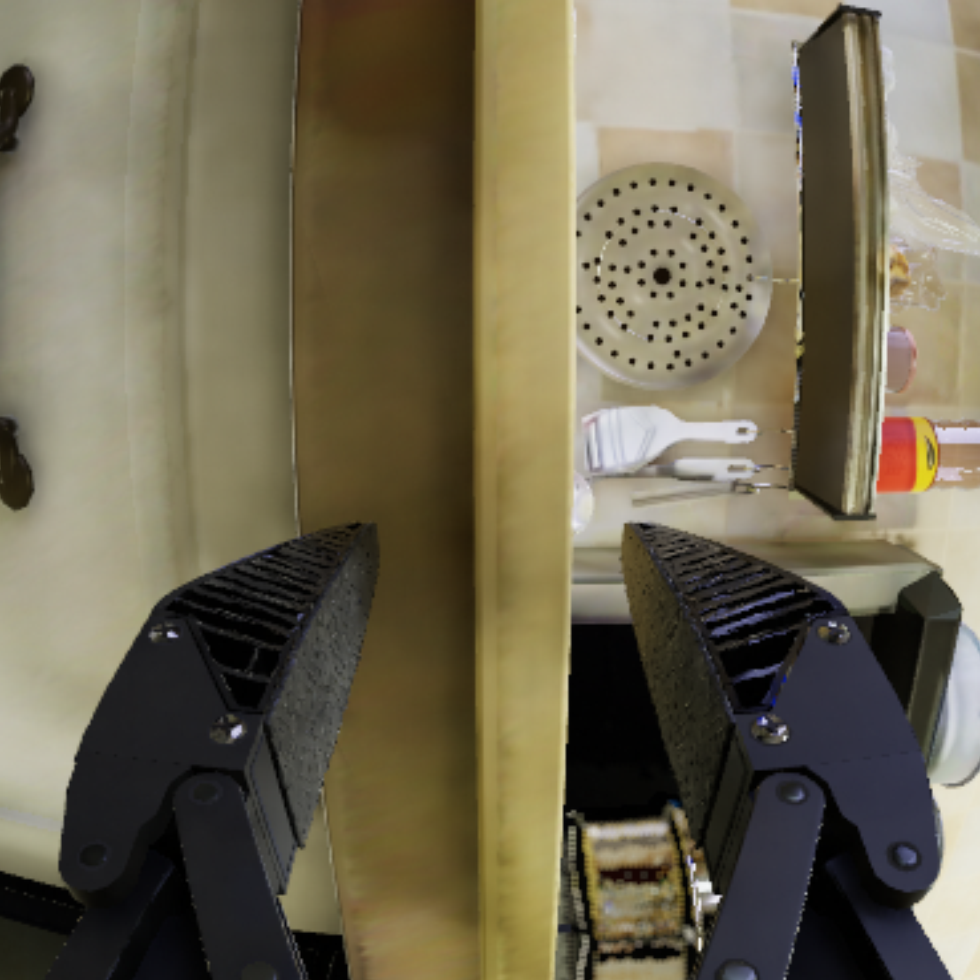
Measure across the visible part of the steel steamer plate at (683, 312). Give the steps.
Actual size ~ 23.4 cm
Edge pixels: (674, 162), (674, 390)
Size in pixels = 390 - 162 = 228 px
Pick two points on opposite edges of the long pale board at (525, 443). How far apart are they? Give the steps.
Actual size ~ 1.6 cm
Edge pixels: (476, 443), (573, 443)
Size in pixels = 573 - 476 = 97 px
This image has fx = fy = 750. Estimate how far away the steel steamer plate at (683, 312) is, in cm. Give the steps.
Depth = focal length * actual size / size in pixels = 750 * 23.4 / 228 = 77.0 cm
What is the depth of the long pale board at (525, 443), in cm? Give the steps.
Depth = focal length * actual size / size in pixels = 750 * 1.6 / 97 = 12.4 cm
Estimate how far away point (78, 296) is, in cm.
20.9
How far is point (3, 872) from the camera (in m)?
0.258
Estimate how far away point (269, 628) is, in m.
0.104
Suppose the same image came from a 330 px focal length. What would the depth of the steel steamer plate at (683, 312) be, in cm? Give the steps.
Depth = focal length * actual size / size in pixels = 330 * 23.4 / 228 = 33.9 cm
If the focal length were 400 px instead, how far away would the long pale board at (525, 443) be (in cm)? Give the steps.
Depth = focal length * actual size / size in pixels = 400 * 1.6 / 97 = 6.6 cm
